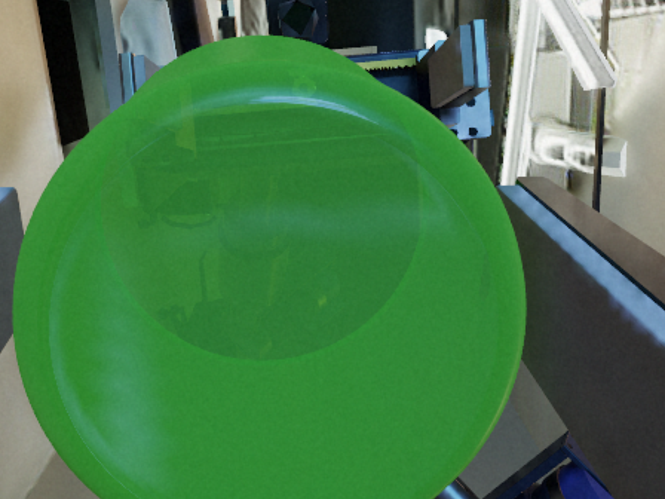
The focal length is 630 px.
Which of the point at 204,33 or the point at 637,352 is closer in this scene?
the point at 637,352

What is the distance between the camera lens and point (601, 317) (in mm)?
62

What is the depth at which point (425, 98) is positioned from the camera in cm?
25.0

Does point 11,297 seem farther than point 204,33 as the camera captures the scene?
No

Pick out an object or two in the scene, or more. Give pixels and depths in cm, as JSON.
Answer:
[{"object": "green plastic cup", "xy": [315, 374], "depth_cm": 6.9}]

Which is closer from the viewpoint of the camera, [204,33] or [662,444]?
[662,444]

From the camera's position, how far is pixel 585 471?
2.118 ft

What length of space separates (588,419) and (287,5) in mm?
221

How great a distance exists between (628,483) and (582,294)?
1.7cm

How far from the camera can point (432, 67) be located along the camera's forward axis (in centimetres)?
21.6

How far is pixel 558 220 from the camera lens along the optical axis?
75 mm

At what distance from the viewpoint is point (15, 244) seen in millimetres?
79

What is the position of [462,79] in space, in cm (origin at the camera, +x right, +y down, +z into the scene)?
(3.6, -4.8, 17.8)

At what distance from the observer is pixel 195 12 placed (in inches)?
52.48

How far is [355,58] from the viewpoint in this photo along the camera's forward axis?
10.62 inches

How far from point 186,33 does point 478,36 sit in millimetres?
1291

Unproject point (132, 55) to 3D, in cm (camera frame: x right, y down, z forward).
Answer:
(-5.7, -5.6, 17.3)

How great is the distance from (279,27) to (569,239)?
8.43 inches
